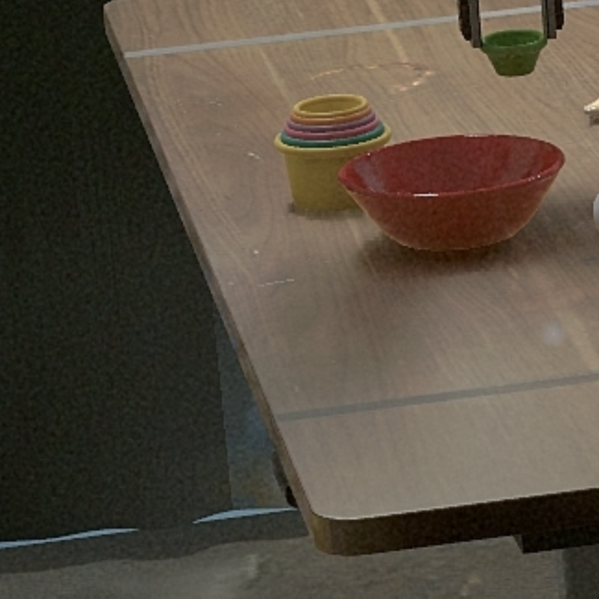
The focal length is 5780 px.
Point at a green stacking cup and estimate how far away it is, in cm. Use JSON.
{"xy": [507, 52], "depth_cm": 421.3}
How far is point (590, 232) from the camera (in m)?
4.15
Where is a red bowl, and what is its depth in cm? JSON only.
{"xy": [427, 209], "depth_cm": 408.4}
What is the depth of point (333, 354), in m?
3.91
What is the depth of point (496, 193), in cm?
408.0
